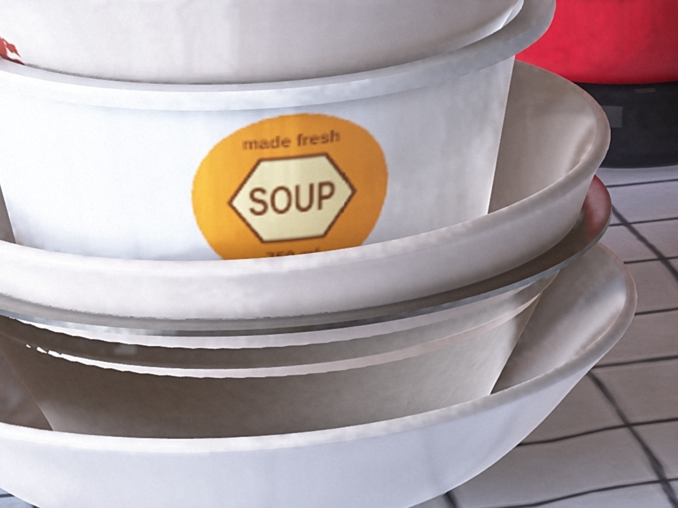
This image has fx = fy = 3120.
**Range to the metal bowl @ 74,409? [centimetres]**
It's about 71.5 cm away.

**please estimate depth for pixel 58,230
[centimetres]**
Pixel 58,230 sits about 70.5 cm away.

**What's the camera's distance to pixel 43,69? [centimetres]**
Depth: 68.5 cm.

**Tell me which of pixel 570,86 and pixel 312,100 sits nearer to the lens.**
That's pixel 312,100.

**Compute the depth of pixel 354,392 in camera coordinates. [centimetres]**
Approximately 69.4 cm.

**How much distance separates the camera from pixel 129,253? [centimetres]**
69.5 cm or so.

